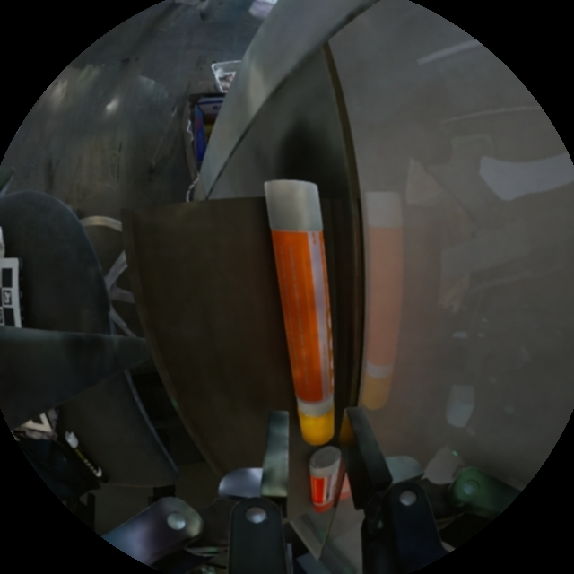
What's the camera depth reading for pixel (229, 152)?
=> It's about 22.4 centimetres away.
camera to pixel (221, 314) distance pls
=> 7.2 centimetres, roughly.
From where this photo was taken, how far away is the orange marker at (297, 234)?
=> The camera is 6.4 centimetres from the orange marker at (297, 234).
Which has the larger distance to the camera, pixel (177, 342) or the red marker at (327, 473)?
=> The red marker at (327, 473) is deeper.
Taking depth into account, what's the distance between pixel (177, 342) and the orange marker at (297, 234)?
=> Roughly 5.4 centimetres in a straight line.
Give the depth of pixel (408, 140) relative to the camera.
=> Its depth is about 4.7 centimetres.
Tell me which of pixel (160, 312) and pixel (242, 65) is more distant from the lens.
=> Pixel (242, 65) is the farther one.
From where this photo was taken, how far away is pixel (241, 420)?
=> The depth is 8.4 centimetres.
